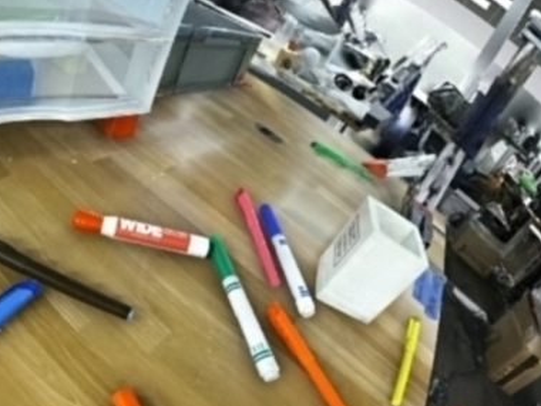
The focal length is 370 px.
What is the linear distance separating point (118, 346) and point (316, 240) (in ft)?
0.891

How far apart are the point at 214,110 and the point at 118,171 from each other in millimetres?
269

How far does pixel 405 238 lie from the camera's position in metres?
0.369

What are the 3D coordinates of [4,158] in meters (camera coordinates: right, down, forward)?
(-0.256, -0.053, 0.293)

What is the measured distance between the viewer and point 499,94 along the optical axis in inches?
22.29

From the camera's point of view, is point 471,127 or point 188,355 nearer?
point 188,355

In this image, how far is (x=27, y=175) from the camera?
0.292 meters

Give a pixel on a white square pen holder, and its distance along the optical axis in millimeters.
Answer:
[349,262], 325 millimeters

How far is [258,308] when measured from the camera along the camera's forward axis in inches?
12.07

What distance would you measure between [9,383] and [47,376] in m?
0.026

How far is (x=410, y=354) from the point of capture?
1.125 ft

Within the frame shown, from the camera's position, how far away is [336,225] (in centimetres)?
48.4

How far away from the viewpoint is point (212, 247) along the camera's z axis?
0.322m

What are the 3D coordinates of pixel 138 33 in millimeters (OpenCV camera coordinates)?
(-116, -162, 305)

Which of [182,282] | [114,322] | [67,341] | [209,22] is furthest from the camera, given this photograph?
[209,22]

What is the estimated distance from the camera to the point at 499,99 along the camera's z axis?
56.9 centimetres

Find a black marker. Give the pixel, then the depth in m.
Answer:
[74, 285], 0.222 m

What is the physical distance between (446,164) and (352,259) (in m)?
0.406

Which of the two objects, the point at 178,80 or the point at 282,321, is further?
the point at 178,80
